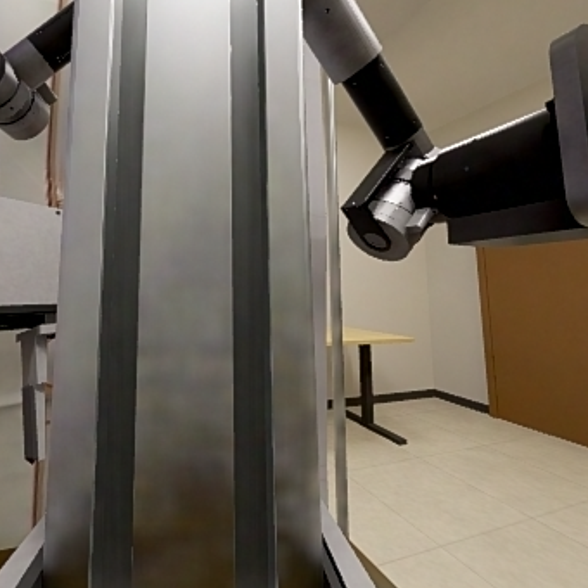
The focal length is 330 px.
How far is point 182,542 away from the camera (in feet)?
0.24

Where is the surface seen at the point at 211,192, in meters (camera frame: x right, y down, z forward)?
(-0.021, -0.025, 0.073)

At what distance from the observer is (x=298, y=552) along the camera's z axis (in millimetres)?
81

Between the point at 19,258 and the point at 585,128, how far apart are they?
1.341ft

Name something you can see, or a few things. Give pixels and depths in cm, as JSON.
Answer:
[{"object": "silver aluminium post", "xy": [161, 377], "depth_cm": 7.1}]

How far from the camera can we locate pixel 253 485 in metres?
0.09

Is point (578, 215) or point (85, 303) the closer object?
point (85, 303)

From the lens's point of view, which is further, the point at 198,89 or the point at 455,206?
the point at 455,206

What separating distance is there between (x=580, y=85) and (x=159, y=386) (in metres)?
0.36

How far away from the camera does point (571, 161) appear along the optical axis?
295 mm

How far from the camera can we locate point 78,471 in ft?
0.22

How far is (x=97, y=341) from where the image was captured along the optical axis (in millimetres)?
67

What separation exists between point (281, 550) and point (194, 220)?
7.3 centimetres

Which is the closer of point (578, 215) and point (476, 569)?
point (578, 215)

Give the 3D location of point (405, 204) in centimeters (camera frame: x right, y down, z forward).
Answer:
(12.0, -12.0, 45.3)

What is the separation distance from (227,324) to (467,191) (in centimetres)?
38.7

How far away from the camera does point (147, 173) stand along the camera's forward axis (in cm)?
6.9

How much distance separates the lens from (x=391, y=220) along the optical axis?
445mm
